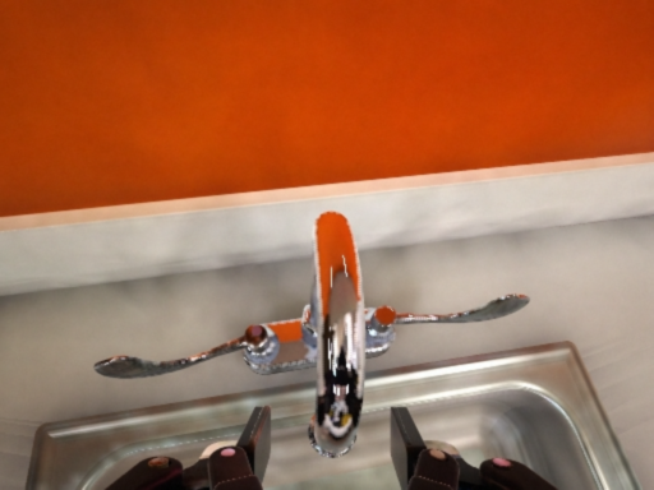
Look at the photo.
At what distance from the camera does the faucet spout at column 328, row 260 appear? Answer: 0.132 metres.
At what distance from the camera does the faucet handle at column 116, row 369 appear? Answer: 0.245 metres.
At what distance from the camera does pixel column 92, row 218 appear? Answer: 0.290 metres.
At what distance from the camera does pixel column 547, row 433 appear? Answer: 0.369 metres.
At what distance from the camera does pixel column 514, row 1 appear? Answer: 0.202 metres.
